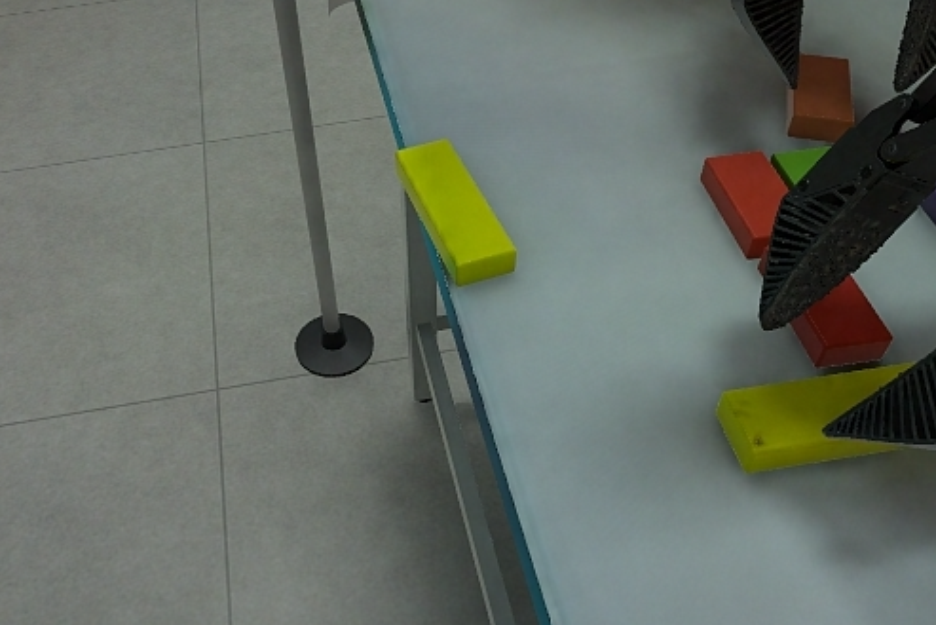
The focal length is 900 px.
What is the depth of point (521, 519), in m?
0.34
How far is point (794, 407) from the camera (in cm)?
35.0
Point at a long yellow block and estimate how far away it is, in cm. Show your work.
Pixel: (464, 223)
Endpoints: (425, 227), (484, 196)
Apparent size = √((484 - 425)² + (227 - 196)²) = 67 px
Real size ≈ 3.3 cm
Depth = focal length × real size / apparent size = 900 × 3.3 / 67 = 44.3 cm
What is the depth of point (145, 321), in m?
1.42
